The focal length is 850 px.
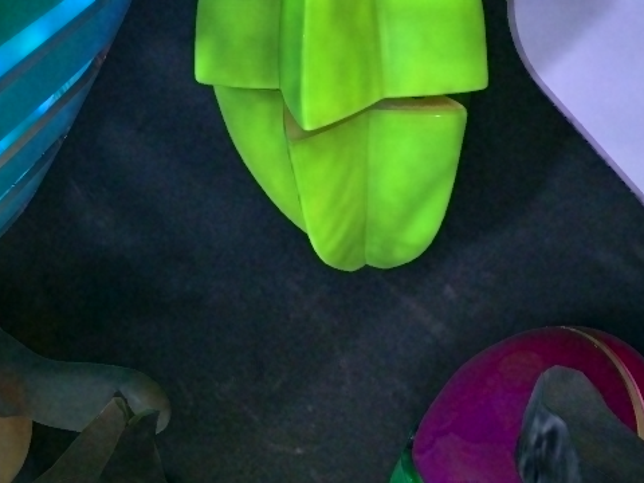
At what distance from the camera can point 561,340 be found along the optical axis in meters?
0.162

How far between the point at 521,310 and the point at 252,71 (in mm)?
83

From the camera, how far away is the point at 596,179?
165 mm

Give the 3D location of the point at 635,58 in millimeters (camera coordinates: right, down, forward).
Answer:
(44, -26, 118)

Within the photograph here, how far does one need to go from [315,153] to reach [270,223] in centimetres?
7.5

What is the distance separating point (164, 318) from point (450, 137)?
13.6 centimetres

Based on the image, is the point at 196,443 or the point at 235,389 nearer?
the point at 235,389

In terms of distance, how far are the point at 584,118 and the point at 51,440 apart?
0.263 meters

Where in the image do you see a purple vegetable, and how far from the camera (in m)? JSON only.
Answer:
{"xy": [643, 393], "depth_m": 0.155}

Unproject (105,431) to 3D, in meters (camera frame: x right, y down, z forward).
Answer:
(-0.025, 0.022, 0.097)

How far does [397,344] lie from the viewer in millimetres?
212

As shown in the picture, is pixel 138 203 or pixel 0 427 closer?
pixel 138 203

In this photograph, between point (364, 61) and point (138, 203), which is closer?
point (364, 61)

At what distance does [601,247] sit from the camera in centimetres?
17.1

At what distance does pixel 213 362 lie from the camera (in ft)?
0.828

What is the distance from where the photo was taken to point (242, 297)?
0.232m

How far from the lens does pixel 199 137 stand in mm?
212

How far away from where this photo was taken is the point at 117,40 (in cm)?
21.1
